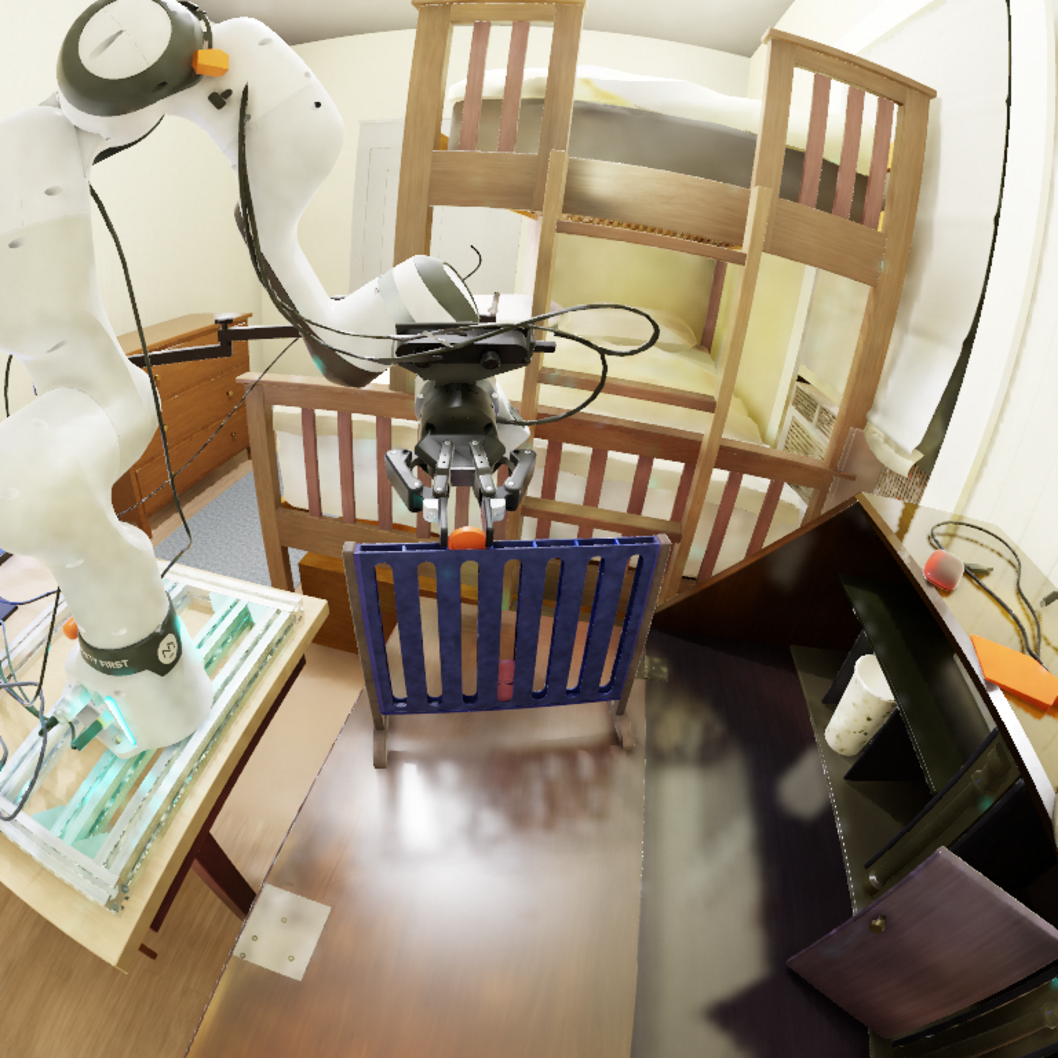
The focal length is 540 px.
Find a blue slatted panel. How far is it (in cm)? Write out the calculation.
Pixel: (628, 646)
Edge pixels: (359, 655), (643, 648)
Size in the image = sqrt((643 - 359)^2 + (655 - 648)^2) = 284 px
Actual size ≈ 27.0 cm
Depth = focal length * actual size / size in the image = 540 * 27.0 / 284 = 51.3 cm
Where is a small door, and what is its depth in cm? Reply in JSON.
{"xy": [919, 971], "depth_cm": 21.7}
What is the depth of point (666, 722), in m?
0.582
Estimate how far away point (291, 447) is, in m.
1.321
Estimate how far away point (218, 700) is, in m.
0.556
